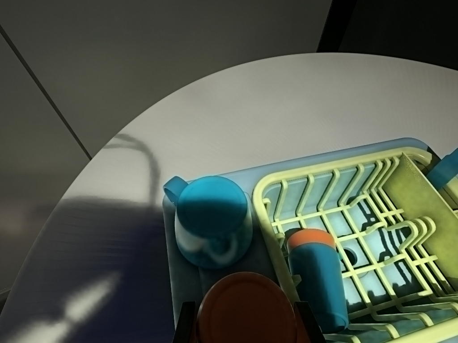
Out of the tumbler and the yellow green dish rack @ (424, 215), the TCP is closer to the tumbler.
In gripper coordinates, the offset from the fingertips to the blue toy cup @ (220, 227) is 1 cm left, 4 cm up and 2 cm forward.
